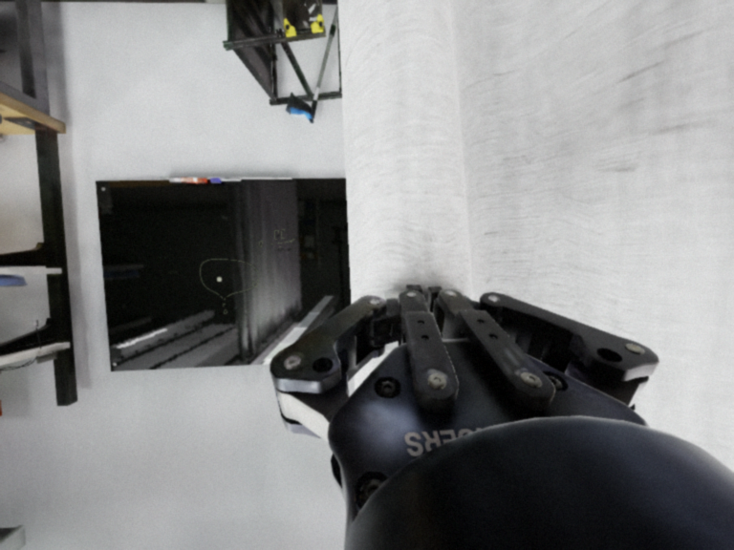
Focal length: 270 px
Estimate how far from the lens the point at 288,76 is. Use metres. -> about 1.28 m
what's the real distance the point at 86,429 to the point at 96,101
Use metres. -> about 1.56 m
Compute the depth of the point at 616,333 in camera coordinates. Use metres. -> about 0.18 m
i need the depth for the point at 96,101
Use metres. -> about 1.25 m
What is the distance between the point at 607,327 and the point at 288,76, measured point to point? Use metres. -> about 1.57 m
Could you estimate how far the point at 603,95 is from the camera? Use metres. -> about 0.18 m
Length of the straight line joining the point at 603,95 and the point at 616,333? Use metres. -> about 0.16 m
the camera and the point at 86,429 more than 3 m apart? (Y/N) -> N
